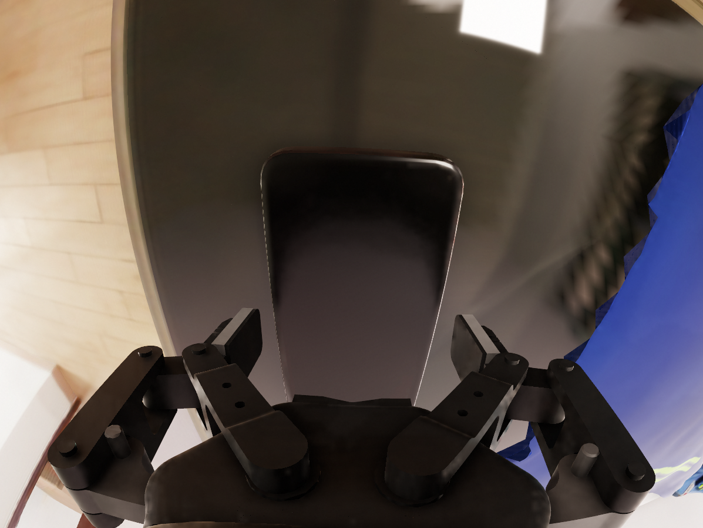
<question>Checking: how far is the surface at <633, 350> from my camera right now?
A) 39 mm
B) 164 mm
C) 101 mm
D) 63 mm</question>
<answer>B) 164 mm</answer>
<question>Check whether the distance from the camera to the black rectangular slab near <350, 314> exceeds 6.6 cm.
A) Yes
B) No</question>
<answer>A) Yes</answer>
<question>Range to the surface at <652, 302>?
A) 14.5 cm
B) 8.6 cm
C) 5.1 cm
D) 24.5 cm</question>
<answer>A) 14.5 cm</answer>
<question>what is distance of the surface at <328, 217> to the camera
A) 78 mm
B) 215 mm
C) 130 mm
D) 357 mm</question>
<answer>C) 130 mm</answer>
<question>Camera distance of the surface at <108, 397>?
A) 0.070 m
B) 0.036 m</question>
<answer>A) 0.070 m</answer>
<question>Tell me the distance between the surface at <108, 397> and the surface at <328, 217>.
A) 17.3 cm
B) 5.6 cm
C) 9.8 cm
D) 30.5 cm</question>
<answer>C) 9.8 cm</answer>
